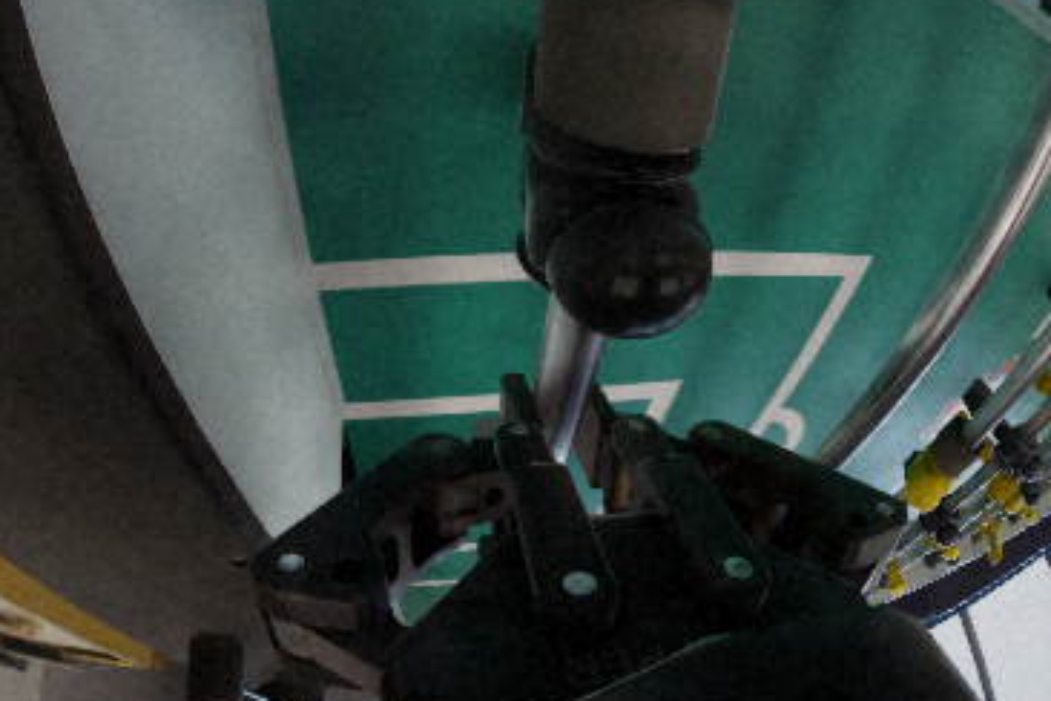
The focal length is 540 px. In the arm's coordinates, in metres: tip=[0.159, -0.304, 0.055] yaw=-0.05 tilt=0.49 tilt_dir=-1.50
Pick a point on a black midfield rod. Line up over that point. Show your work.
Black midfield rod: at (1023, 443)
Going straight down, the gripper lands at: (513, 276)
Offset right in the picture ≈ 0.432 m
Offset up in the picture ≈ -0.104 m
Picture right, in the arm's axes = (cos(yaw), sin(yaw)) = (cos(-0.05), sin(-0.05)) = (0.999, -0.050)
Picture up, in the arm's axes = (-sin(yaw), cos(yaw)) = (0.050, 0.999)
Move = offset right · picture right + offset up · picture up = 0.432 · (0.999, -0.050) + (-0.104) · (0.050, 0.999) = (0.426, -0.125) m
New position = tip + move = (0.159, -0.304) + (0.426, -0.125) = (0.585, -0.429) m
Length of the move = √(0.426² + (-0.125)²) = 0.444 m
Lined up before the move (within 0.02 m)? 0.444 ≥ 0.02, so no
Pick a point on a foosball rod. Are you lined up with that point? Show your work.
Foosball rod: at (954, 458)
Going straight down, the gripper lands at: (513, 276)
Offset right in the picture ≈ 0.283 m
Offset up in the picture ≈ -0.078 m
Picture right, in the arm's axes = (cos(yaw), sin(yaw)) = (cos(-0.05), sin(-0.05)) = (0.999, -0.050)
Picture up, in the arm's axes = (-sin(yaw), cos(yaw)) = (0.050, 0.999)
Move = offset right · picture right + offset up · picture up = 0.283 · (0.999, -0.050) + (-0.078) · (0.050, 0.999) = (0.279, -0.092) m
New position = tip + move = (0.159, -0.304) + (0.279, -0.092) = (0.438, -0.396) m
Length of the move = √(0.279² + (-0.092)²) = 0.294 m
Lined up (within 0.02 m)? 0.294 ≥ 0.02, so no
